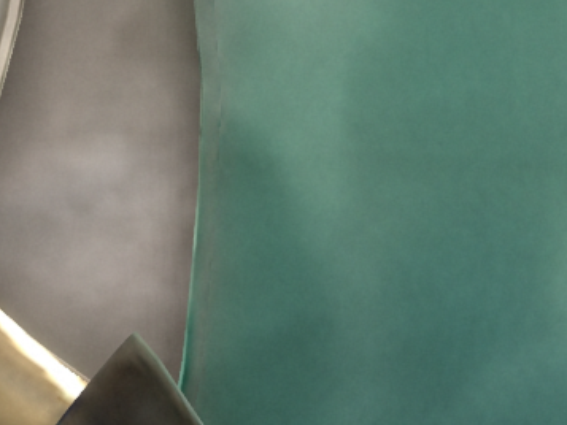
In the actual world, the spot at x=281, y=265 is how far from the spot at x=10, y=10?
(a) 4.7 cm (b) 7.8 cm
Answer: a
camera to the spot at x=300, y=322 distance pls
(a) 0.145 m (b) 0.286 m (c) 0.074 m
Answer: a
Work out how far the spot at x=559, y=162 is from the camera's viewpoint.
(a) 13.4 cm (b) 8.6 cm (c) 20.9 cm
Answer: a
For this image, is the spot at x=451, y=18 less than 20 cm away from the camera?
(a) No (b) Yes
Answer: b
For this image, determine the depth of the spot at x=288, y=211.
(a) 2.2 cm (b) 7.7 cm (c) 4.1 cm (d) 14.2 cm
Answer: d
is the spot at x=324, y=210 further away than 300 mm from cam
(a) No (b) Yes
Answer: a
